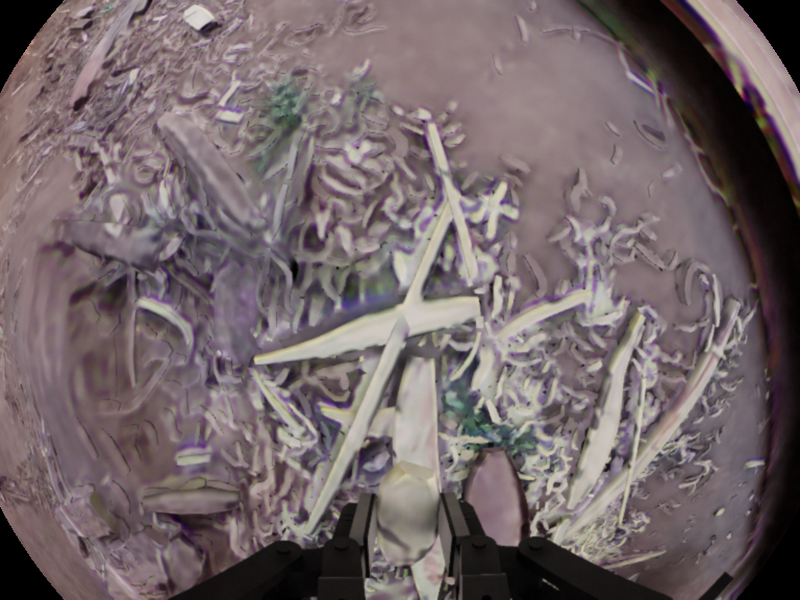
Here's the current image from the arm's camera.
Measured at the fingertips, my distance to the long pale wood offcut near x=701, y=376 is 21.6cm.
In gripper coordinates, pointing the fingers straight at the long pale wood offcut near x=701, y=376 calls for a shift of 21.1cm to the right and 4.4cm up.
